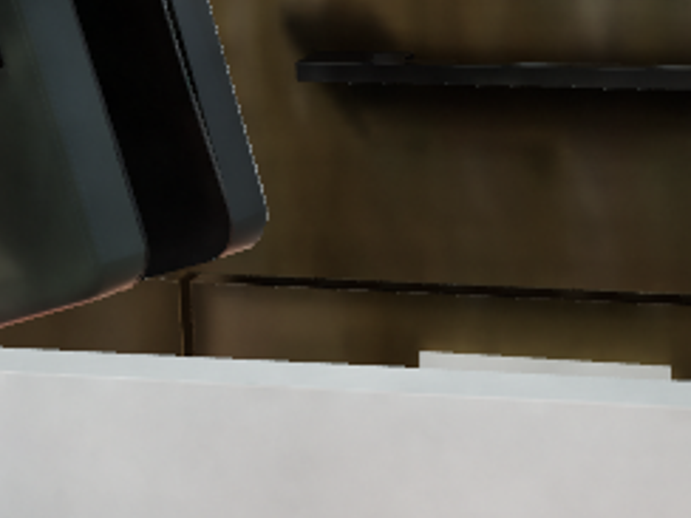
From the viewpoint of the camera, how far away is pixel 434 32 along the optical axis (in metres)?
0.962

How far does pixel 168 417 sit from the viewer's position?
1.575 ft

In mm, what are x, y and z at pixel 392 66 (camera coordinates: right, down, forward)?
(16, -66, 948)

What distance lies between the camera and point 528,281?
3.195 feet

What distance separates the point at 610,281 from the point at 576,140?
0.051 meters

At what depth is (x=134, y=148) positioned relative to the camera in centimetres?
25.7

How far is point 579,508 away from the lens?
1.503ft

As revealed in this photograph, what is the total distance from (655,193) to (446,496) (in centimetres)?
49.6

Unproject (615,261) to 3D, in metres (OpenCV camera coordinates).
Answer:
(0.094, 0.001, 0.961)

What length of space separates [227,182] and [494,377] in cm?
22.0

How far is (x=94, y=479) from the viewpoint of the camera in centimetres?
48.8

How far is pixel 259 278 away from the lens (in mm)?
1039

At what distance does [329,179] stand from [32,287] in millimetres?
748

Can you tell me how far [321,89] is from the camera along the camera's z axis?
98.1cm

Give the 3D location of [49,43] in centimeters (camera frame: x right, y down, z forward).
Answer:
(-2.5, -1.8, 23.9)

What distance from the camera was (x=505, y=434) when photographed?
1.507 ft
